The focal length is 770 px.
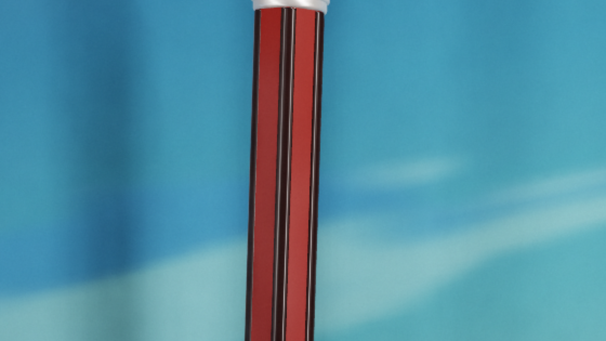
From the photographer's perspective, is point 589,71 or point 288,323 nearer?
point 288,323

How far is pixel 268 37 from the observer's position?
0.072 m

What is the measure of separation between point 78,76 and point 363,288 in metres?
0.046

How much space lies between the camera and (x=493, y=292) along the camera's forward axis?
99 mm

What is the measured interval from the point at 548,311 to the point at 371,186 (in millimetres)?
28

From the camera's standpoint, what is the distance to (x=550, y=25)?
3.92 inches

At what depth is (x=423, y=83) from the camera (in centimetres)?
10.0

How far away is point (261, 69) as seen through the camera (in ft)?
0.237

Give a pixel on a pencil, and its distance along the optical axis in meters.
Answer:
(287, 283), 0.072 meters

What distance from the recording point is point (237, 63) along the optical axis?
3.93 inches

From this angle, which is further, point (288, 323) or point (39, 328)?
point (39, 328)

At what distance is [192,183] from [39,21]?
0.093 feet

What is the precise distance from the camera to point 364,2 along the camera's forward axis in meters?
0.100

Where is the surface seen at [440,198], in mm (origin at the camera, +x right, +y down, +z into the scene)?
(18, 4, 99)

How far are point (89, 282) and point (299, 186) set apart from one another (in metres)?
0.041

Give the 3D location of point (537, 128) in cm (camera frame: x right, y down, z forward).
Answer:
(3.0, -0.5, 9.9)

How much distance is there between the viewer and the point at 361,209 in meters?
0.099
